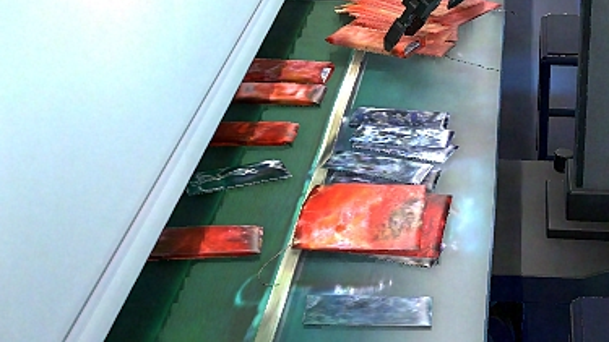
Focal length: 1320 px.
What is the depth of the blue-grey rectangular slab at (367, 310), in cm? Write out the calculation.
Actual size ≈ 19.2 cm
Edges: (305, 310), (431, 310)
Size in the image = 431 − 305 = 126 px
Distance from the camera = focal length × actual size ÷ size in the image = 1320 × 19.2 ÷ 126 = 201.1 cm
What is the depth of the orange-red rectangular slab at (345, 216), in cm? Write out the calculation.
Actual size ≈ 21.2 cm
Edges: (298, 215), (423, 218)
Size in the image = √((423 − 298)² + (218 − 215)²) = 125 px
Distance from the camera = focal length × actual size ÷ size in the image = 1320 × 21.2 ÷ 125 = 223.9 cm
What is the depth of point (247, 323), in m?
1.98
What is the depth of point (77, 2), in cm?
112.3
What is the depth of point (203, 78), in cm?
158.4
